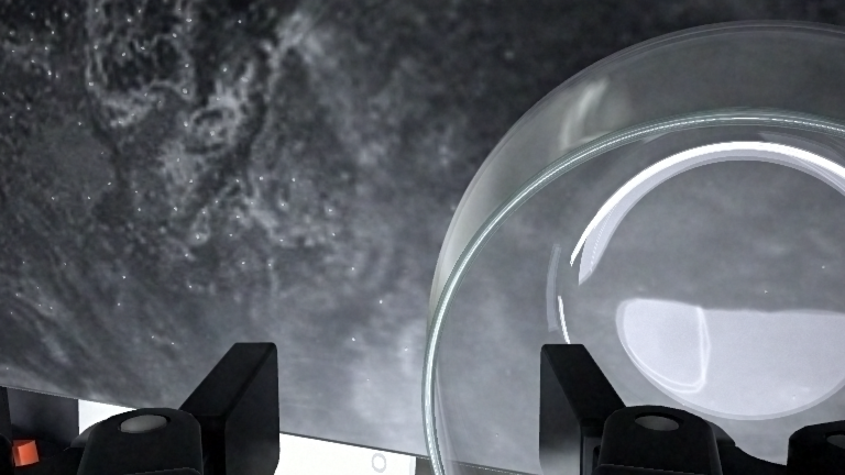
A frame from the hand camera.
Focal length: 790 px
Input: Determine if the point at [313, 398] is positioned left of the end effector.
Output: yes
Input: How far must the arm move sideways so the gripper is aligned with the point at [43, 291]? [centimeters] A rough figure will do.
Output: Probably 14 centimeters to the left.
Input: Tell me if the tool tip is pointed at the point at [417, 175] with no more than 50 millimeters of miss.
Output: yes
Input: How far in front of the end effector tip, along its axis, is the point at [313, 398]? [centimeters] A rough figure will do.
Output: About 11 centimeters, forward only.
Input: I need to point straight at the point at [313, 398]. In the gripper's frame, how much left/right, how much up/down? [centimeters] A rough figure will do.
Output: It's 3 centimeters to the left and 4 centimeters down.
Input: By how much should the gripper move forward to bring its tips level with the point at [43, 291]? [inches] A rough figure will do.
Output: 6 inches forward.
